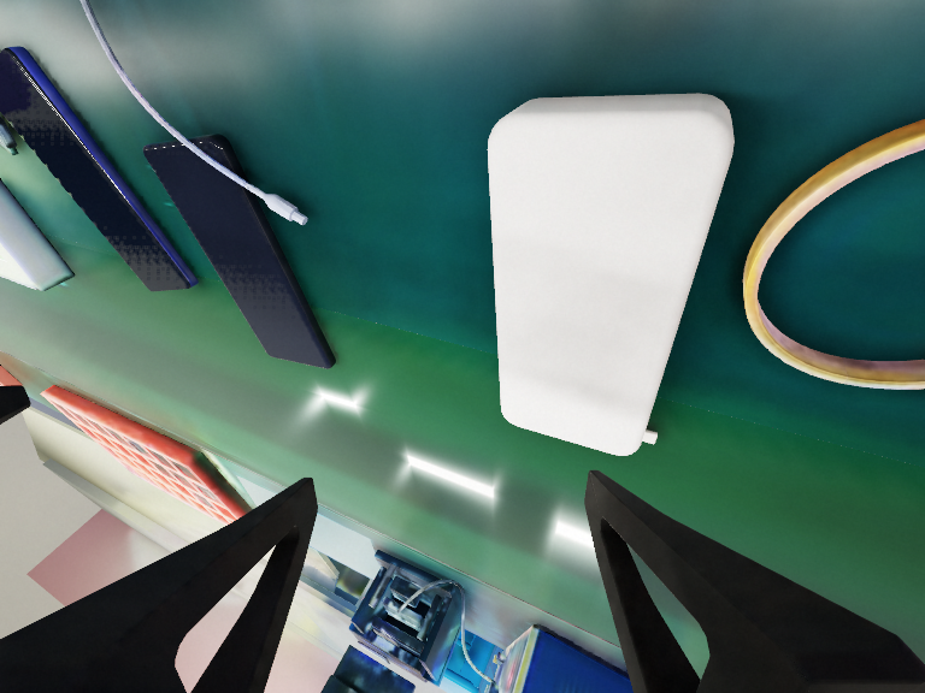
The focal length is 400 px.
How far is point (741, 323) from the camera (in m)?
0.159
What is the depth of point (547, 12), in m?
0.125
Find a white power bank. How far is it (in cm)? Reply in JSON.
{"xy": [565, 314], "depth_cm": 15.6}
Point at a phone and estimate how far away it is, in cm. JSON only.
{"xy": [269, 277], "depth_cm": 26.2}
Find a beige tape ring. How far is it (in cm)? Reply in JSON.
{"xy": [834, 367], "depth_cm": 14.7}
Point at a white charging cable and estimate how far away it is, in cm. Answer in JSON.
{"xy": [300, 218], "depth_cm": 21.4}
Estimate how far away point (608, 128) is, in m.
0.111
